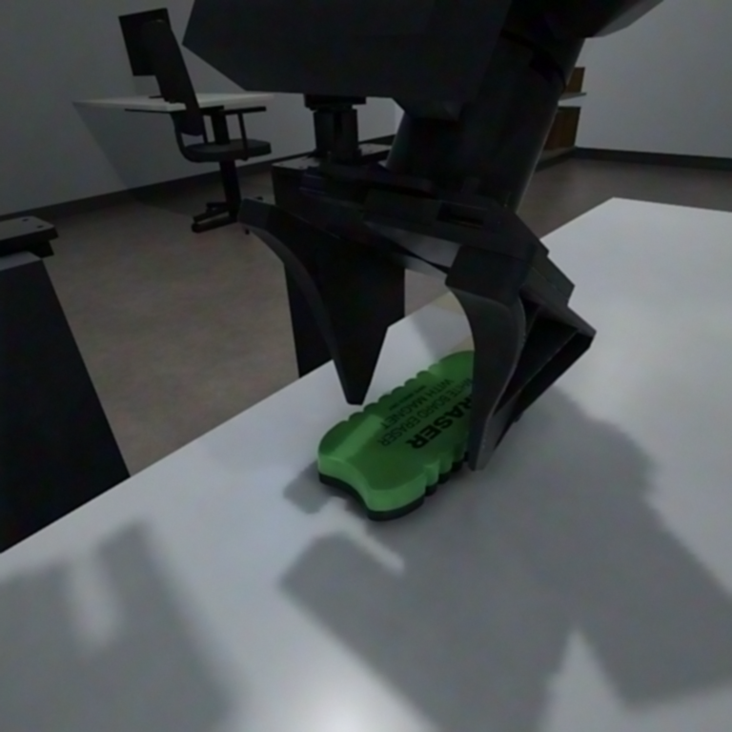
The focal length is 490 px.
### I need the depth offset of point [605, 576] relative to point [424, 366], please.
around -13.3 cm

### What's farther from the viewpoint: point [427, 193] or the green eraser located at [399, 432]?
the green eraser located at [399, 432]

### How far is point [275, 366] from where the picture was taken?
around 174.0 cm

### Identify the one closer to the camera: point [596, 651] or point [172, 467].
point [596, 651]

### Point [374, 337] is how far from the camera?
around 26.5 cm

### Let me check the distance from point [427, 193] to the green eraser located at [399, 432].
around 12.3 cm

